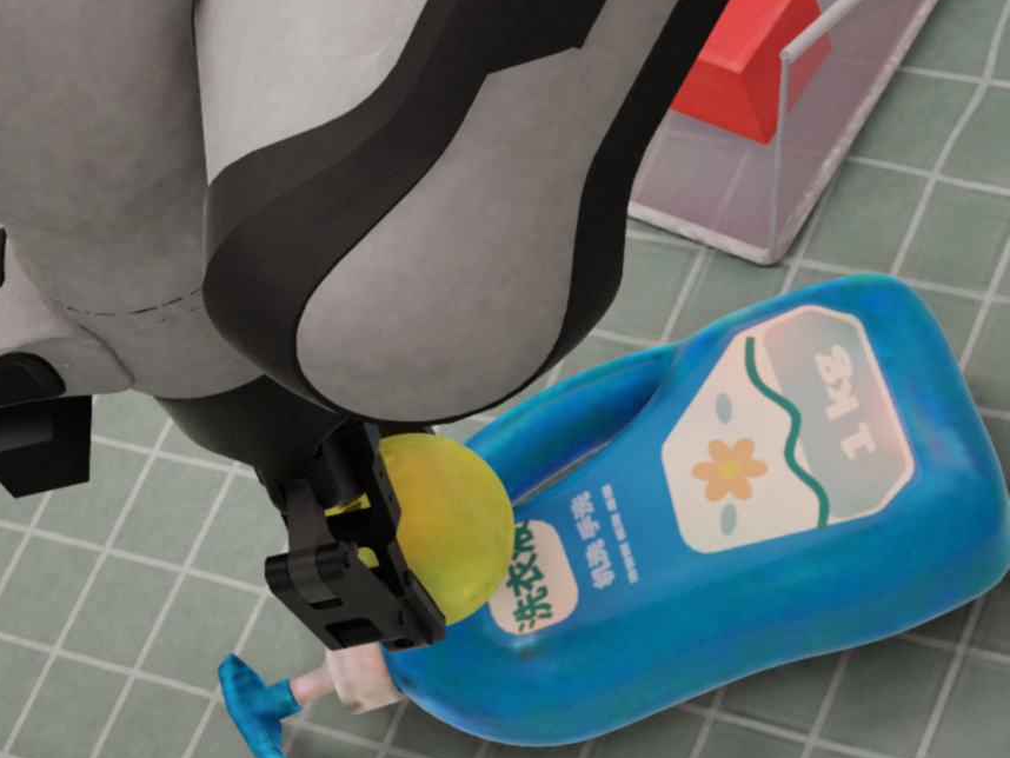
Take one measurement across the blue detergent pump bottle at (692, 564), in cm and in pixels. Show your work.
Real size ≈ 12.8 cm
Edges: (622, 356), (732, 681)
Apparent size = √((732 - 622)² + (681 - 356)²) = 343 px
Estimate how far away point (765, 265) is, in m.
1.13
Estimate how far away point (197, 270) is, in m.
0.80
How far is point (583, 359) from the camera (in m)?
1.14
